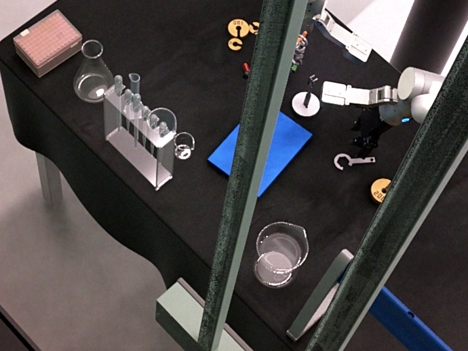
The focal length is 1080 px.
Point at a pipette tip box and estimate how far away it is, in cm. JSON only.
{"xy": [35, 43], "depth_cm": 217.3}
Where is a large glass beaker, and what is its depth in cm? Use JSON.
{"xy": [281, 267], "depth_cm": 195.3}
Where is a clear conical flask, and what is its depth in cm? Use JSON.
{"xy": [91, 80], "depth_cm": 211.8}
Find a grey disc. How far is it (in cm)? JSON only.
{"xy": [305, 112], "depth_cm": 218.0}
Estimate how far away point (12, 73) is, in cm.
221.0
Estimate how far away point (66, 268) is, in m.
2.812
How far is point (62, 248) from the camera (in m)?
2.836
